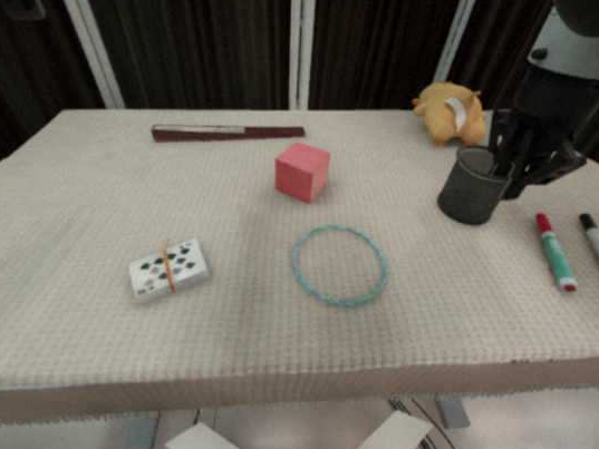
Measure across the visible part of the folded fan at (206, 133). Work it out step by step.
Physical span ≈ 32.6 cm
Opposite edges: (151, 133), (305, 133)
Apparent span = 305 - 151 = 154 px
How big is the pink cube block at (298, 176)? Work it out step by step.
Physical span ≈ 9.2 cm
Opposite edges: (292, 196), (309, 146)
Apparent span = sqrt((309 - 292)^2 + (196 - 146)^2) = 53 px
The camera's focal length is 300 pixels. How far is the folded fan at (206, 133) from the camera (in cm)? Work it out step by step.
Depth = focal length * physical span / apparent span = 300 * 32.6 / 154 = 63.5 cm
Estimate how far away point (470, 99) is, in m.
0.596
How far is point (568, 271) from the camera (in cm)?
39.5
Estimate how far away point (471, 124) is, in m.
0.632
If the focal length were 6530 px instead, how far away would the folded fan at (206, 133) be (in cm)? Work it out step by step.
Depth = focal length * physical span / apparent span = 6530 * 32.6 / 154 = 1382.3 cm
